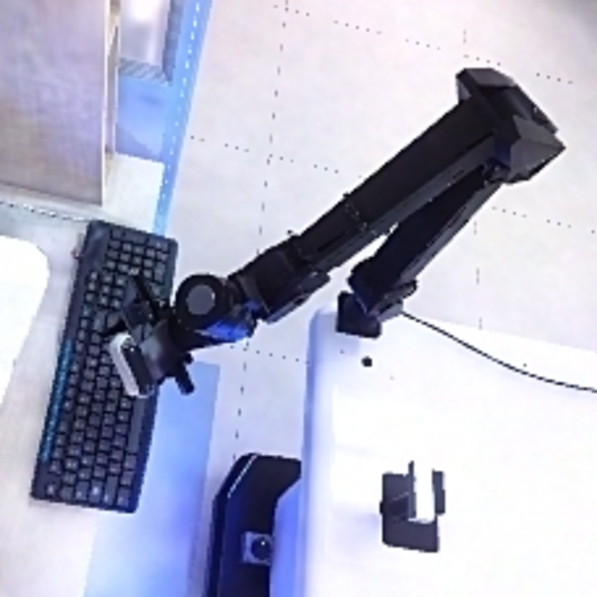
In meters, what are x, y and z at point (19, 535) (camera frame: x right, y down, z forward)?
(-0.363, 0.309, 0.623)

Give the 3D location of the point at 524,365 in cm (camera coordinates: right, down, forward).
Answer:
(36.4, 13.1, 103.9)

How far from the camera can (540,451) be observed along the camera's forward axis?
3.140ft

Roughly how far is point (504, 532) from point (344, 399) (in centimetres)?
30.4

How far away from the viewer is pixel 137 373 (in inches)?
23.06

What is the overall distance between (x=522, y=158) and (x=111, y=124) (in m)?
0.616

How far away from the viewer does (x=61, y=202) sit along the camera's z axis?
2.985ft

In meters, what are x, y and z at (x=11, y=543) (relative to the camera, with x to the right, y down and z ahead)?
(-0.371, 0.317, 0.615)

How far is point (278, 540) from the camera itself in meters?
1.273

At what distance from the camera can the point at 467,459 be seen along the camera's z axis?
2.967ft

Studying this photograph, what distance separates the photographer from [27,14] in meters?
0.671

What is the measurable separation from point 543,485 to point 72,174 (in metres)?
0.883

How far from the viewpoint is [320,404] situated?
874 millimetres

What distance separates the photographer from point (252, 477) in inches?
54.50

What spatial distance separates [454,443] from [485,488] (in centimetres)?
8.0

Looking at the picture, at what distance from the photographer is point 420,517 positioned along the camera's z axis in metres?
0.690
